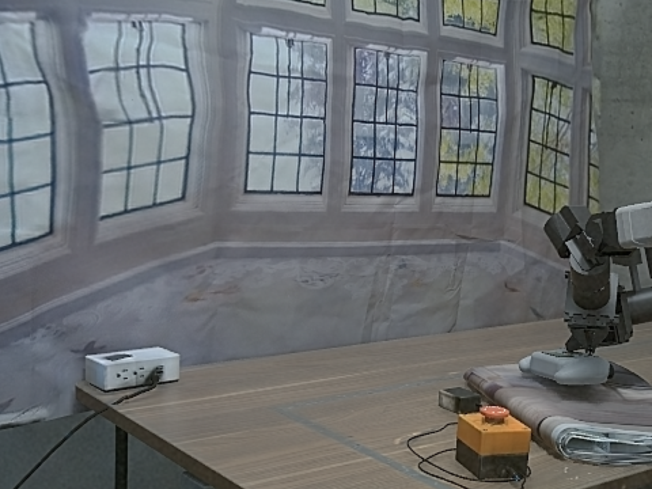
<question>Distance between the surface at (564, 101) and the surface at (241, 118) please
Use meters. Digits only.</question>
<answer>0.91</answer>
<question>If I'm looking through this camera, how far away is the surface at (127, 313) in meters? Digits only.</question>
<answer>1.67</answer>
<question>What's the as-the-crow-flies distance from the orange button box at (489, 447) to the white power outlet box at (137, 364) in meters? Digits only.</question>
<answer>0.61</answer>
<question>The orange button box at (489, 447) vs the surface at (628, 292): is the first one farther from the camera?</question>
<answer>no</answer>
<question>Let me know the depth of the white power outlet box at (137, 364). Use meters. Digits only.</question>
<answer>1.60</answer>
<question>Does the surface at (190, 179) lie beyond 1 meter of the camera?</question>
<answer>yes</answer>
